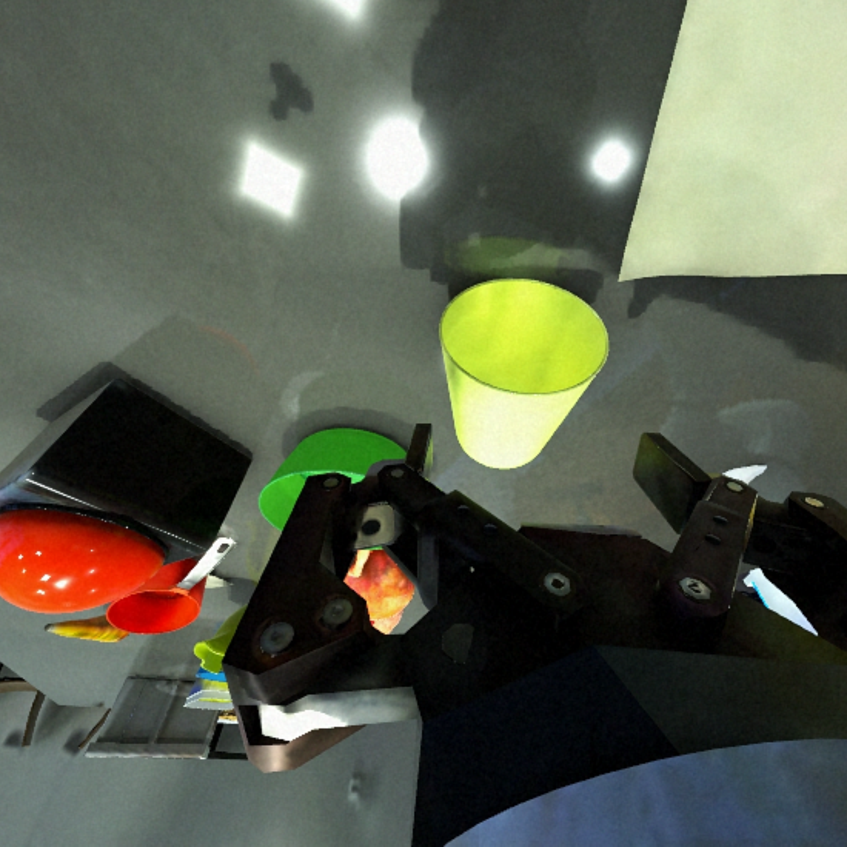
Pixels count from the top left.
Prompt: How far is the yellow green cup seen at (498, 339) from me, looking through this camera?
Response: 223 mm.

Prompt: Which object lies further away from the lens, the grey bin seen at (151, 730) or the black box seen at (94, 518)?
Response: The grey bin.

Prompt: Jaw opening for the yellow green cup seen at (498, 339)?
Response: 74 mm.

